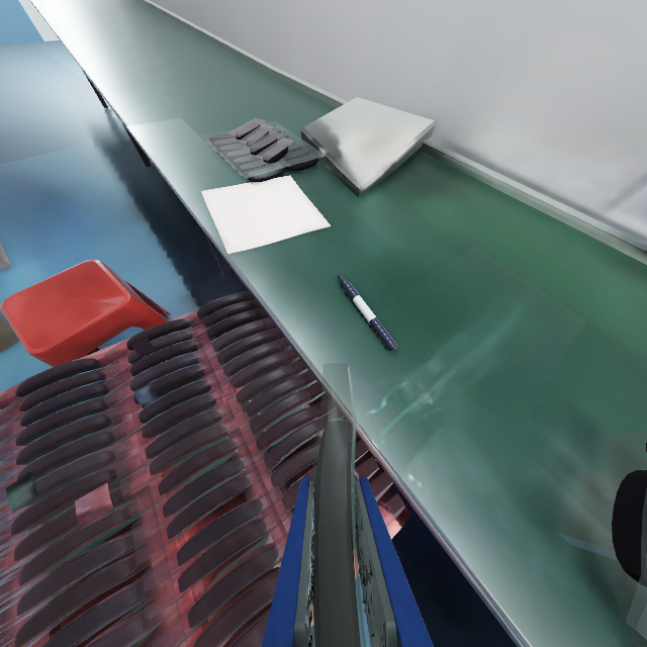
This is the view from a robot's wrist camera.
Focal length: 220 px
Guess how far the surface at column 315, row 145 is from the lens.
527mm

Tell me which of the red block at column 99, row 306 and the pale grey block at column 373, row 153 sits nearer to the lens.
The pale grey block

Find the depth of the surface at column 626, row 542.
164mm

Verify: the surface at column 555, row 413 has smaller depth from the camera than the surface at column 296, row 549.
No

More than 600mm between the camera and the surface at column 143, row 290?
Yes

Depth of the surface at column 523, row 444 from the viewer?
242mm

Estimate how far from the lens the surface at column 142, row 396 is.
278mm

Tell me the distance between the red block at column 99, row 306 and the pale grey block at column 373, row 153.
869mm

